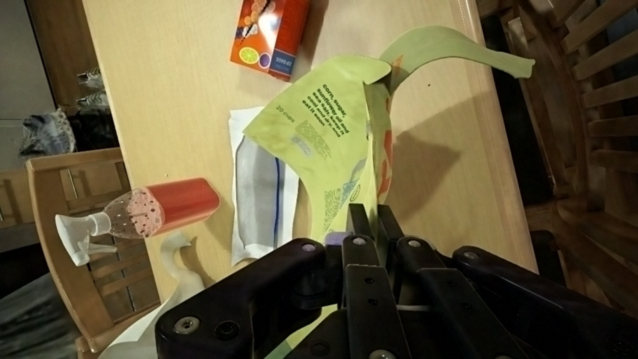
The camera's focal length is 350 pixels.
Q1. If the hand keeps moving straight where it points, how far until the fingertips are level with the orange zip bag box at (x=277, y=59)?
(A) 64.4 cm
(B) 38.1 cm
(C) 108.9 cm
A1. (B)

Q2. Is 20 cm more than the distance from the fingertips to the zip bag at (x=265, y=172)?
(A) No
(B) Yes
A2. (A)

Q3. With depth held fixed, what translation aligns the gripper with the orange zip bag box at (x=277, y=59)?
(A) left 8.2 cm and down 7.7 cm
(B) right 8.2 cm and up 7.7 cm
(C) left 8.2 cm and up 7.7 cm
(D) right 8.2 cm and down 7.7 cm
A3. (C)

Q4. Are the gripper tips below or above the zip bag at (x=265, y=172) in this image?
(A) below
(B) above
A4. (A)

